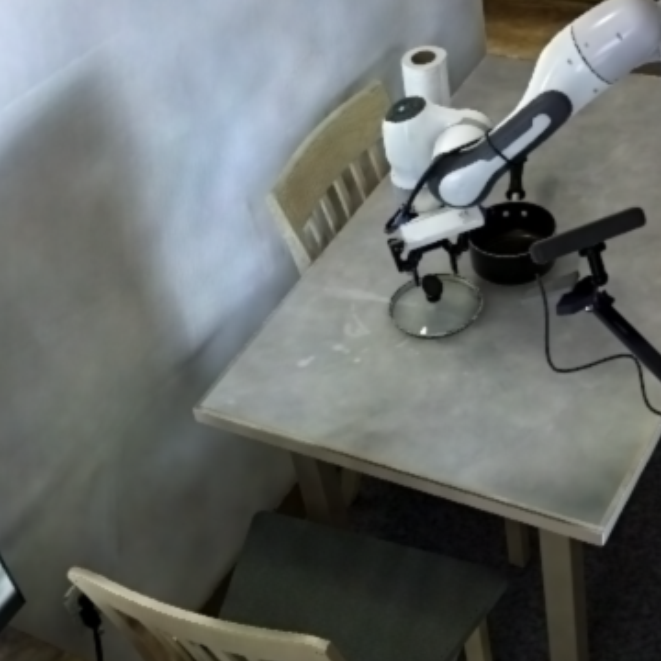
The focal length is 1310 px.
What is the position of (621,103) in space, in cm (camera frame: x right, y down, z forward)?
(60.9, -47.3, 276.8)

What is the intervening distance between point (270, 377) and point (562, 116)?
2.295ft

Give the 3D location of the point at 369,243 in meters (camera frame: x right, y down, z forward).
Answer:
(0.077, -0.168, 2.558)

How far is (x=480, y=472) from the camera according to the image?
2.066m

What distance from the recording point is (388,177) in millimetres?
2713

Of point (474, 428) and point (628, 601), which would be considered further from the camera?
point (628, 601)

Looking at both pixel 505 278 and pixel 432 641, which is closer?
pixel 432 641

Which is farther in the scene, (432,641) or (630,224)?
(432,641)

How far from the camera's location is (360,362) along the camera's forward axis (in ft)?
7.568

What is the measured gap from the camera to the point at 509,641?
2.707m

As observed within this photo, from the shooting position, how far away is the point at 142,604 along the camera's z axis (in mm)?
1808

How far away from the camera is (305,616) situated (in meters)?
2.276

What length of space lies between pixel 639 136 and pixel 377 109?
1.754ft

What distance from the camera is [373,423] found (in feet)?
7.183

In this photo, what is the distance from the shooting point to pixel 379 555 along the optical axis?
2350 millimetres

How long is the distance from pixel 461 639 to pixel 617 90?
49.64 inches

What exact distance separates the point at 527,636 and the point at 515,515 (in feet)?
2.600
